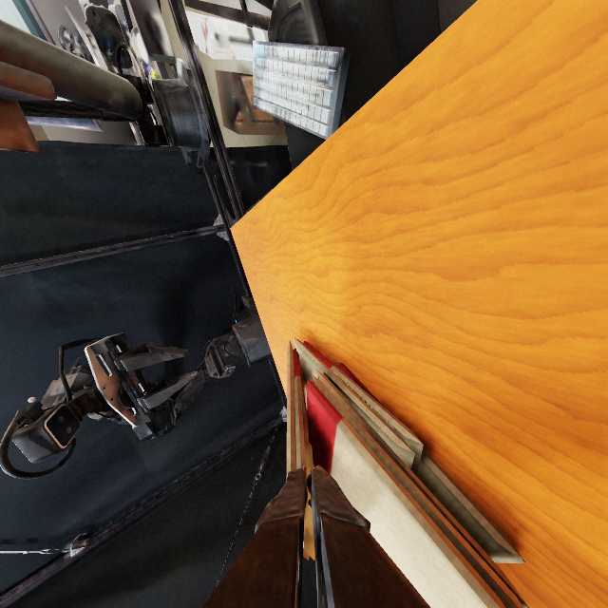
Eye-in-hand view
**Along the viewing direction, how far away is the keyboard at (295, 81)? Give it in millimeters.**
497 mm

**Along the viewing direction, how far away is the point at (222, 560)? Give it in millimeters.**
493 mm

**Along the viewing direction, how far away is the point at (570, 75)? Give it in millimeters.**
30 mm

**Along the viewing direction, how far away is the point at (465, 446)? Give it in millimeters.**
68 mm

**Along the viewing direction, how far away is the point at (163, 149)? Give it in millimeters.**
555 mm

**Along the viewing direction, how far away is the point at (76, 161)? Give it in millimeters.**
510 mm

